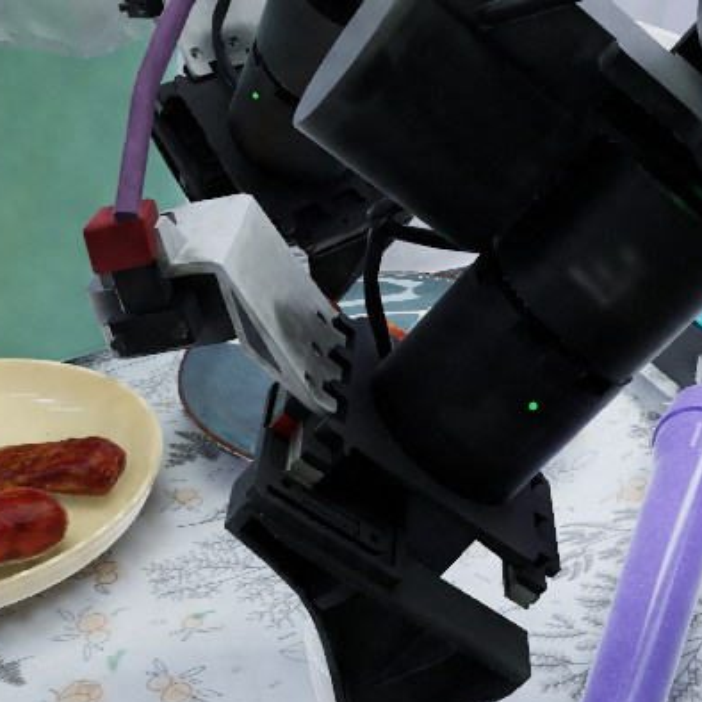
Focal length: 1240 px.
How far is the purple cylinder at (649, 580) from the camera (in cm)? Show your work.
Actual span ≈ 3.3 cm
Edge pixels: (622, 572), (698, 597)
Apparent span = sqrt((698 - 622)^2 + (597 - 572)^2) = 80 px
Distance from the camera = focal length * actual span / apparent span = 1240 * 3.3 / 80 = 51.1 cm
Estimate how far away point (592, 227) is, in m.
0.323
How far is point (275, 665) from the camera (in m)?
0.516
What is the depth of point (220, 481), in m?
0.625
